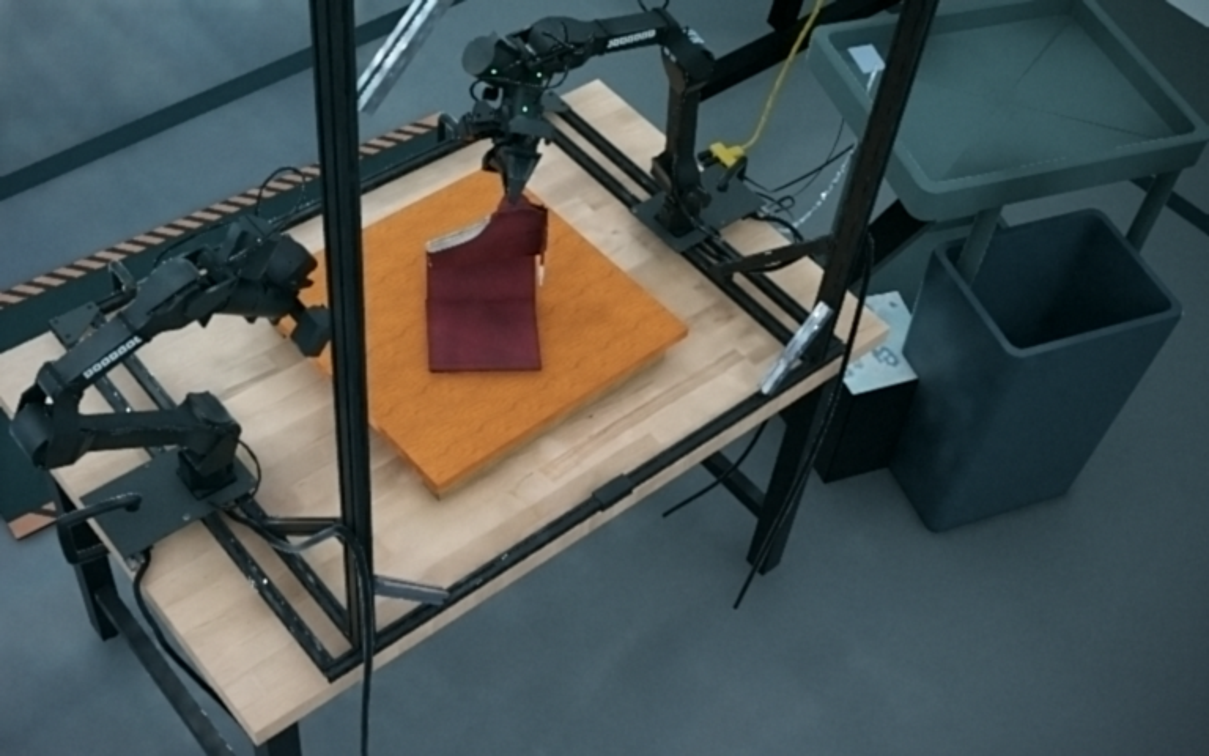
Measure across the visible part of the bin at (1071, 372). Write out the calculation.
Actual span ≈ 70.8 cm
Edge pixels: (912, 505), (1103, 212)
Span in the image = sqrt((1103 - 912)^2 + (505 - 212)^2) = 350 px
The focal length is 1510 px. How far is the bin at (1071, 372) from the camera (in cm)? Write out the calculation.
Distance = focal length * actual span / span in the image = 1510 * 70.8 / 350 = 305.5 cm
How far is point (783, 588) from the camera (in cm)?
305.0
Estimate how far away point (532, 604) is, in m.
2.969
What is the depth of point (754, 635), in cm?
297.2
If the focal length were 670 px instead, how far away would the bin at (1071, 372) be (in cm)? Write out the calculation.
Distance = focal length * actual span / span in the image = 670 * 70.8 / 350 = 135.5 cm
